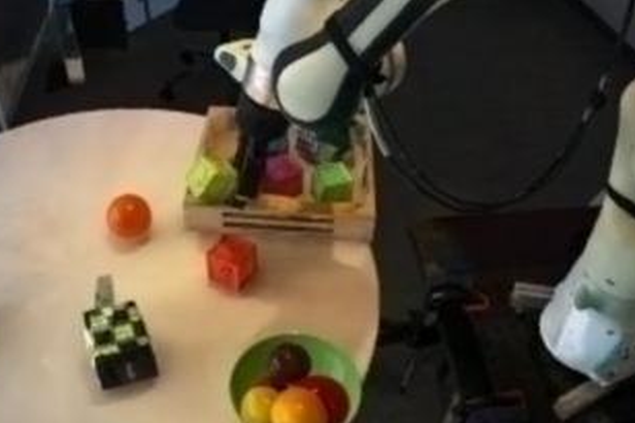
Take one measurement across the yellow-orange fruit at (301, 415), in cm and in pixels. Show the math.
True size ≈ 5.9 cm
Opposite edges: (272, 415), (327, 415)
Size in pixels = 327 - 272 = 55 px
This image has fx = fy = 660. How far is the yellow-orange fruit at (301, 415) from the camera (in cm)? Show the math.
Depth = focal length × true size / size in pixels = 660 × 5.9 / 55 = 70.8 cm
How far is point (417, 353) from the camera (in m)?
1.030
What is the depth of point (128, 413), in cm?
81.0
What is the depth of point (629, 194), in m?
0.696
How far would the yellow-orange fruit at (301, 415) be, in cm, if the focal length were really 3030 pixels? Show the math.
Depth = focal length × true size / size in pixels = 3030 × 5.9 / 55 = 325.0 cm
